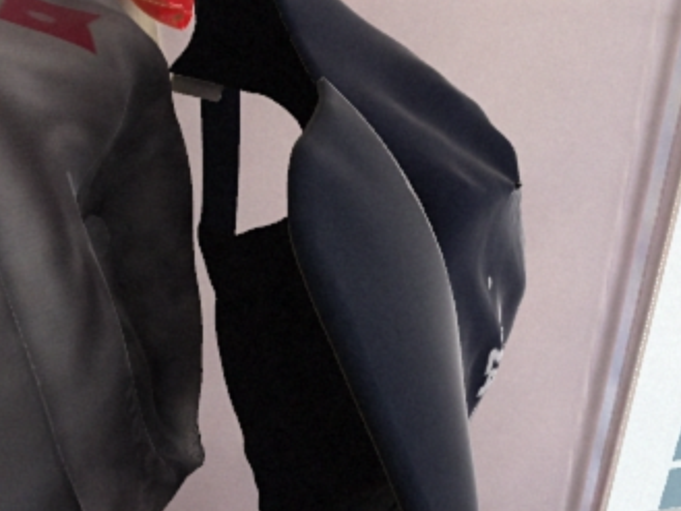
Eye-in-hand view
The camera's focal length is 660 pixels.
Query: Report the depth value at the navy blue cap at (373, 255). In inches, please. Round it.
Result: The estimated depth of the navy blue cap at (373, 255) from the camera is 4 in.
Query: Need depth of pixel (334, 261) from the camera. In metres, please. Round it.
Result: From the viewpoint of this photo, pixel (334, 261) is 0.10 m away.
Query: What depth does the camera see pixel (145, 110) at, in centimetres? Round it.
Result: The range from the camera to pixel (145, 110) is 26 cm.
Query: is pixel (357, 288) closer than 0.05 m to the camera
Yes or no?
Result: no
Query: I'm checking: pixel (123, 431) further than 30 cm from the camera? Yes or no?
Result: no
